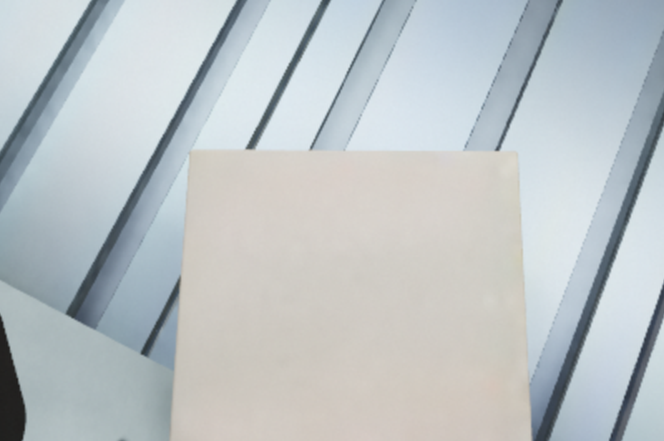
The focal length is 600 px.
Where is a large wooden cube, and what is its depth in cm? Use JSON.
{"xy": [316, 267], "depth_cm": 10.3}
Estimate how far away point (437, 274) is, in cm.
10.2
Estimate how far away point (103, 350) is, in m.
0.155
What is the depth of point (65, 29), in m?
0.177
